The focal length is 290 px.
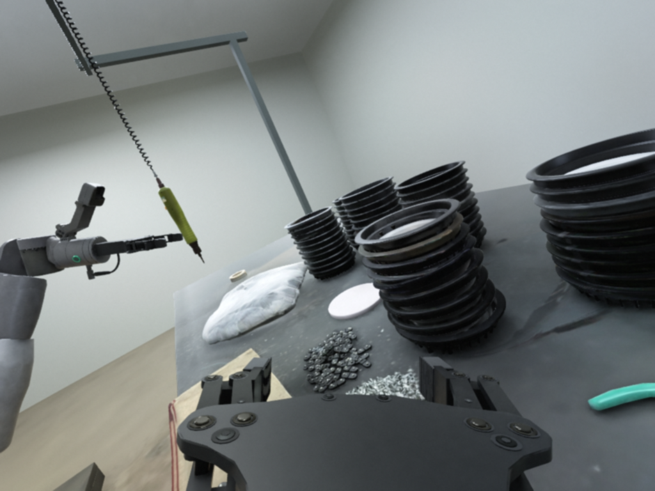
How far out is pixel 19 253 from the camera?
0.587 metres

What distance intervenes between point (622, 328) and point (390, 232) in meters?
0.263

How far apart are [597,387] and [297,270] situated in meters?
0.634

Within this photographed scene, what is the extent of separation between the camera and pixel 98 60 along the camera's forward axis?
1416mm

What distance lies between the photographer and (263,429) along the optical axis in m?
0.069

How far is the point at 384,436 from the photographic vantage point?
0.067m

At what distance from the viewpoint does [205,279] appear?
1616 millimetres

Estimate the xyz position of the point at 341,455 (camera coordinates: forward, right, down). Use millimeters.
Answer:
(60, 3, 44)

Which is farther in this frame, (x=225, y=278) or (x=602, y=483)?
(x=225, y=278)

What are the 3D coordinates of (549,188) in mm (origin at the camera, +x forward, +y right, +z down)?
(303, 235, -60)

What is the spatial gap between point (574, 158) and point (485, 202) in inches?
19.22

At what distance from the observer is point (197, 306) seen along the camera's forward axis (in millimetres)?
1088

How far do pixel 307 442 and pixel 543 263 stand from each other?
0.495 metres

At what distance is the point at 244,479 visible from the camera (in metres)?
0.052

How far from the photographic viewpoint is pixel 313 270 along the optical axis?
2.468ft

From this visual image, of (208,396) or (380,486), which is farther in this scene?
(208,396)

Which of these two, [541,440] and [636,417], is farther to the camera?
[636,417]
